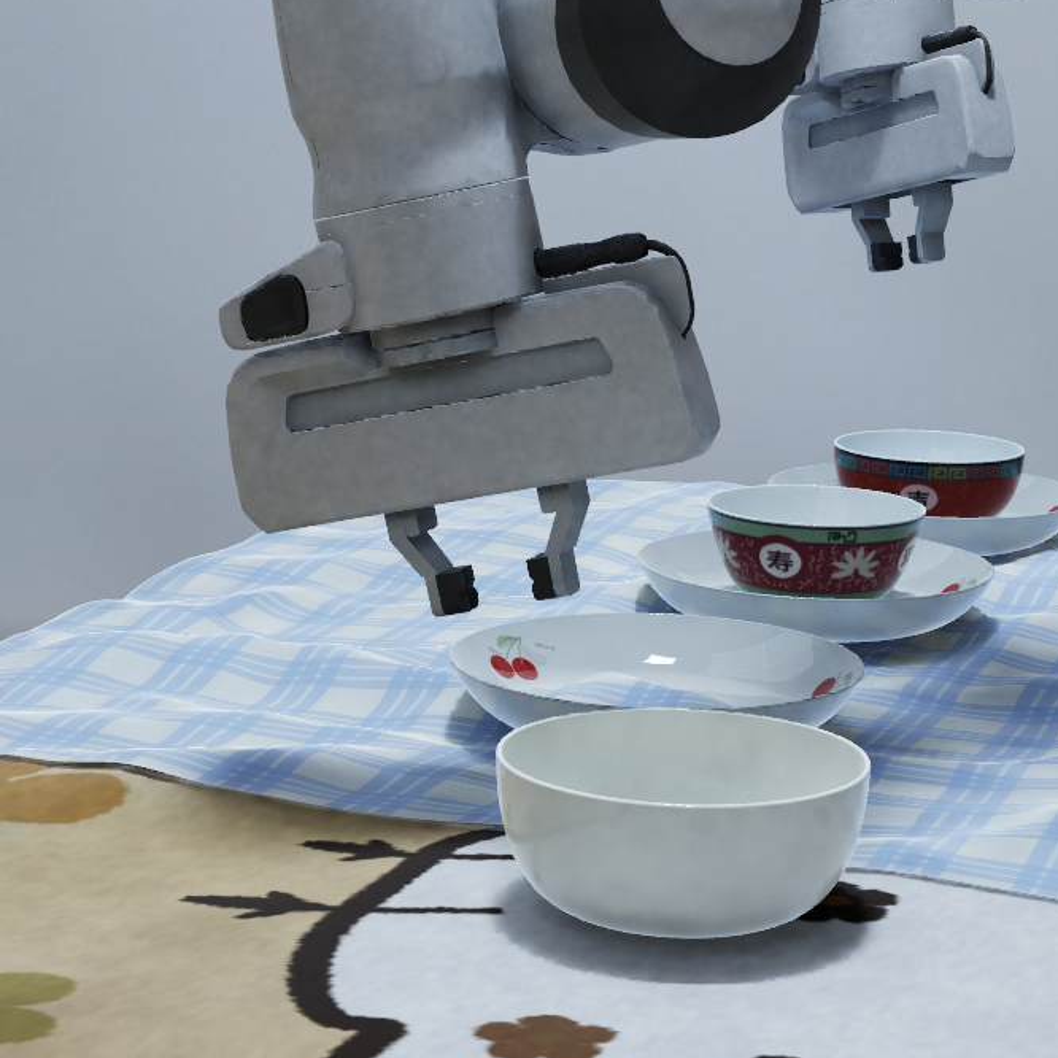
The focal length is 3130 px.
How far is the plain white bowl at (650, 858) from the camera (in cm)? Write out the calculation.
Real size ≈ 12.9 cm
Opposite edges: (503, 823), (862, 823)
Size in the image = 862 − 503 = 359 px
Depth = focal length × real size / size in the image = 3130 × 12.9 / 359 = 112.5 cm
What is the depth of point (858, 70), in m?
1.942
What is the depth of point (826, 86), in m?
2.014
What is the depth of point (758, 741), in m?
1.212
